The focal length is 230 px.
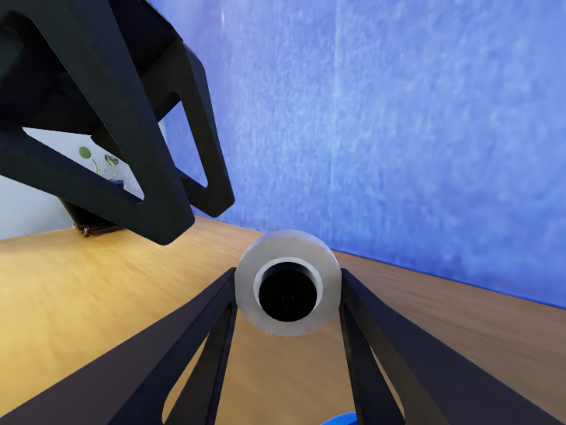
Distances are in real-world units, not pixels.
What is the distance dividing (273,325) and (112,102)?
100mm

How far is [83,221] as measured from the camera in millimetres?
582

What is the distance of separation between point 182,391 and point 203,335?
28 millimetres

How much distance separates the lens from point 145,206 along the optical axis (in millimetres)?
74

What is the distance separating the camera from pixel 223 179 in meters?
0.115

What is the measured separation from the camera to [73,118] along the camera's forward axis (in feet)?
0.357

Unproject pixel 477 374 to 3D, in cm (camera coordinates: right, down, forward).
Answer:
(3.8, 3.2, 4.4)

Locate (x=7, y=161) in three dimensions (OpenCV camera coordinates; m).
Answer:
(-0.077, -0.014, 0.068)

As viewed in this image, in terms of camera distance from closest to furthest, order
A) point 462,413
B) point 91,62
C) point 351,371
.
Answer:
point 462,413, point 91,62, point 351,371

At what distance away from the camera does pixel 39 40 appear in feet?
0.204

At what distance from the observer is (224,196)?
0.117 m

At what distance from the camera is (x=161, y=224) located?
0.251ft

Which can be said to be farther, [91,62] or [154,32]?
[154,32]

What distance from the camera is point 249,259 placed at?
9.9 centimetres

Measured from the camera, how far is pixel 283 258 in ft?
0.322

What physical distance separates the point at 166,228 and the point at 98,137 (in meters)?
0.085

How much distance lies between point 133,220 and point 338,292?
83mm

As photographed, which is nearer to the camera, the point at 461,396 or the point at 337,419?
the point at 461,396

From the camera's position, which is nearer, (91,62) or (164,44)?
(91,62)

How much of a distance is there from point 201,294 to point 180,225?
24mm

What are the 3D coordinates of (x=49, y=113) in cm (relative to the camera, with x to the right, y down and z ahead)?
(-9.6, -4.1, 9.9)

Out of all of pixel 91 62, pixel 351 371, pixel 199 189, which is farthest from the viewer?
pixel 199 189

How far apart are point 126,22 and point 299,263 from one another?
0.112m
